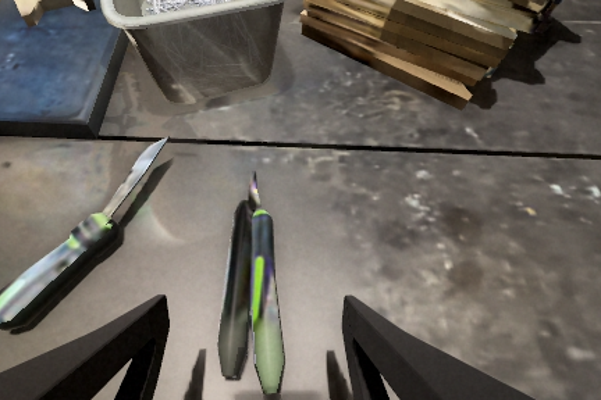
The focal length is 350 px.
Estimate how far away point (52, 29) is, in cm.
29.1
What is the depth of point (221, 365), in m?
0.166
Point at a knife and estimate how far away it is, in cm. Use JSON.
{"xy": [13, 304], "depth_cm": 17.4}
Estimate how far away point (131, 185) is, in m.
0.211
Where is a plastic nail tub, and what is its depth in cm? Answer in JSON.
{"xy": [187, 68], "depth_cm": 24.4}
